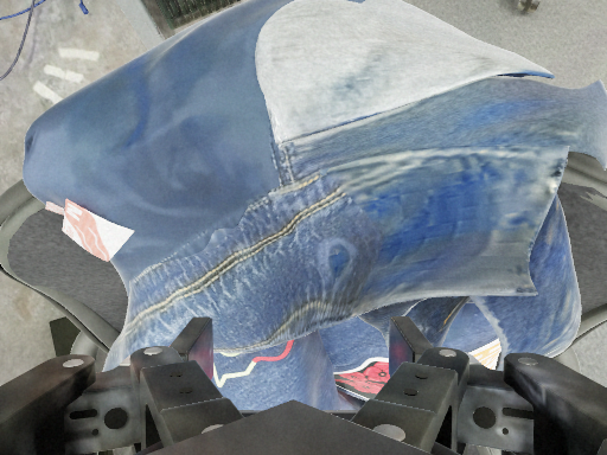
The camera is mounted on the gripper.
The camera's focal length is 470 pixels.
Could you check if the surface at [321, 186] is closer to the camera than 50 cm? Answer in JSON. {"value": true}
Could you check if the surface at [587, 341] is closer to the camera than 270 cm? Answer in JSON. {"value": true}
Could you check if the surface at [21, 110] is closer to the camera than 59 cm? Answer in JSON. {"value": false}
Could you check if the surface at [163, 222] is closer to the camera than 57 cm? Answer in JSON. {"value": true}
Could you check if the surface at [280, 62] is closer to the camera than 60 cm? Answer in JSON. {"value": true}
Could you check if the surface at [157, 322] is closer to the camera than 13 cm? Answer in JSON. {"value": false}
